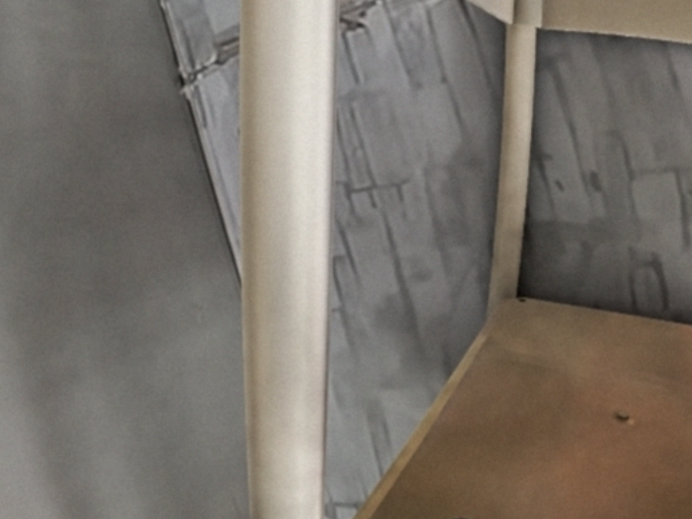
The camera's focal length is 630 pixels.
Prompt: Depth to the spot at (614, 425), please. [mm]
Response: Somewhere near 205mm.

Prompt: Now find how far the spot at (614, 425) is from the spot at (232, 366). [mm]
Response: About 271mm.

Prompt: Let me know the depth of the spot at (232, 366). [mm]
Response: The depth is 413mm.

